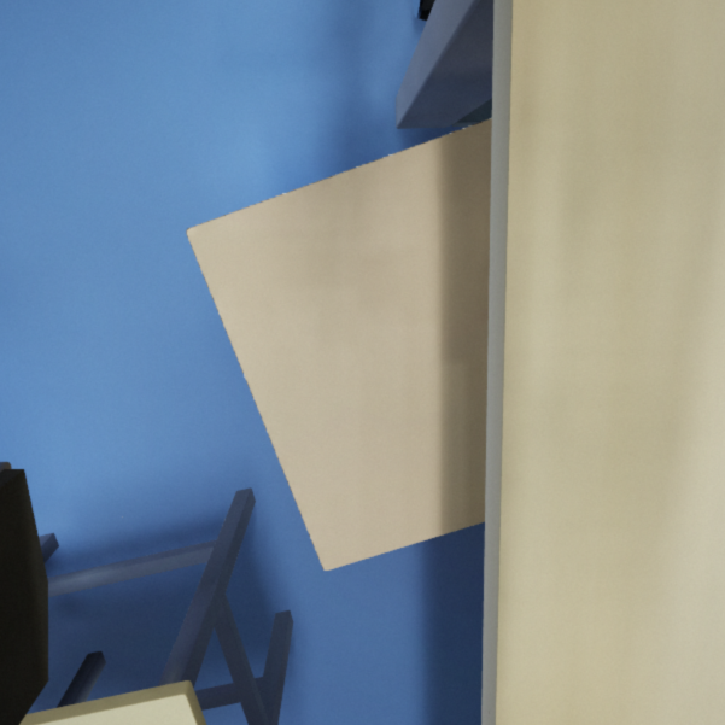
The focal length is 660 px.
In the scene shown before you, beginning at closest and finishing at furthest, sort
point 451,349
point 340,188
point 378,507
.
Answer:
point 340,188
point 451,349
point 378,507

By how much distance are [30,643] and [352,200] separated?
0.424 meters

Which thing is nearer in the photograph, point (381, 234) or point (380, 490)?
point (381, 234)

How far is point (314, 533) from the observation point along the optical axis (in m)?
0.532

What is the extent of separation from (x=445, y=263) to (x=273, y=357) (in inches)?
5.71

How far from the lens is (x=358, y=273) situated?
1.570 feet

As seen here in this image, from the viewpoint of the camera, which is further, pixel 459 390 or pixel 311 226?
pixel 459 390

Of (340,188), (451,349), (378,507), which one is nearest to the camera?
(340,188)

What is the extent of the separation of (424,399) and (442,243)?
118 mm

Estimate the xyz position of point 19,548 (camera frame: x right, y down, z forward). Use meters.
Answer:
(-0.034, 0.018, 0.065)

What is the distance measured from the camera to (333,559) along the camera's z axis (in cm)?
53.8

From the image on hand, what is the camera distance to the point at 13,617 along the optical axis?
6.4 centimetres

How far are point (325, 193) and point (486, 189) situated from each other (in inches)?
4.47

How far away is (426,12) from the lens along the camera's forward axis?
2.518ft

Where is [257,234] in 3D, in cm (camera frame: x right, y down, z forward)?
(-7.5, -9.1, 47.1)

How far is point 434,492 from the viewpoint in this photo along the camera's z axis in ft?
1.717

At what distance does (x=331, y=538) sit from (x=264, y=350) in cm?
16.3

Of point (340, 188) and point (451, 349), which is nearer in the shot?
point (340, 188)

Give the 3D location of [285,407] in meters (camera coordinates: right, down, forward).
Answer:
(-0.059, 0.034, 0.504)

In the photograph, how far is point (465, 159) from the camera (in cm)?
45.9

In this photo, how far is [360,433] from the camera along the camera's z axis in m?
0.510

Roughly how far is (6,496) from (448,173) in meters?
0.434

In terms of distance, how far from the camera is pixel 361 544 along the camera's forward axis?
535 mm
